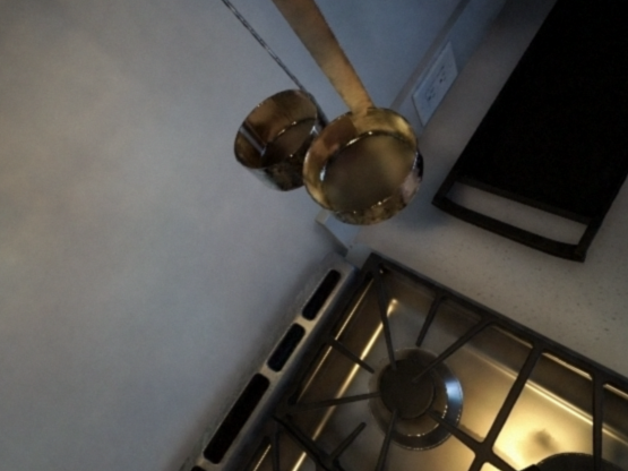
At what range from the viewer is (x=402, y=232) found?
66.4 cm

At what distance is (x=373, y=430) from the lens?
1.929 ft

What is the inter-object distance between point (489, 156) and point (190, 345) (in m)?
0.524

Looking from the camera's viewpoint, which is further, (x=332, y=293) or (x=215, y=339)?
(x=332, y=293)

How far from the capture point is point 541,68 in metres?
0.646

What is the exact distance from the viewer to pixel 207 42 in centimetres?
39.5

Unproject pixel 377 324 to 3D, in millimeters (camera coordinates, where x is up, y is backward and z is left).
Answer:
(-142, -645, -102)

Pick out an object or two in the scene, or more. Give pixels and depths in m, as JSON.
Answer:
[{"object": "black tray", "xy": [586, 154], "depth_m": 0.558}, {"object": "metal ladle", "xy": [280, 139], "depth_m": 0.310}]

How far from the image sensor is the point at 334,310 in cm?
62.0

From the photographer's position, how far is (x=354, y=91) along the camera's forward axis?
0.698 feet

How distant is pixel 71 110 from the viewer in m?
0.336

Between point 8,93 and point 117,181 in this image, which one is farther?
point 117,181

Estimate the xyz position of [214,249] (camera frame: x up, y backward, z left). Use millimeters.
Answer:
(-18, -507, 125)

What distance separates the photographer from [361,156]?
24.3 cm

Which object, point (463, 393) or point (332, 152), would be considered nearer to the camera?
point (332, 152)

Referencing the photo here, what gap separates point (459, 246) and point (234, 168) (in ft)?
1.171

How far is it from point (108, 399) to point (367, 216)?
17.01 inches

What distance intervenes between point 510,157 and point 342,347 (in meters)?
0.383
